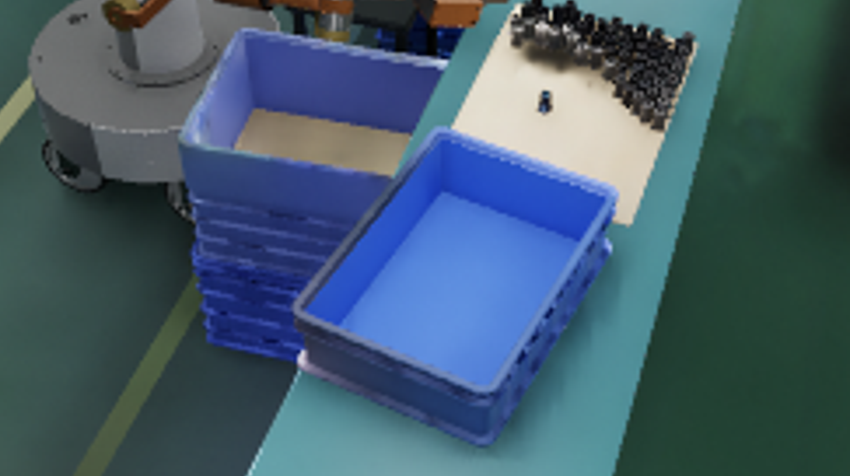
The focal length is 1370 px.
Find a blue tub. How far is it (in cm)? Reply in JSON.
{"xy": [484, 316], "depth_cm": 184.0}
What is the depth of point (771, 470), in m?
1.690
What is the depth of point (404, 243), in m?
1.935
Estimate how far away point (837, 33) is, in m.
2.288
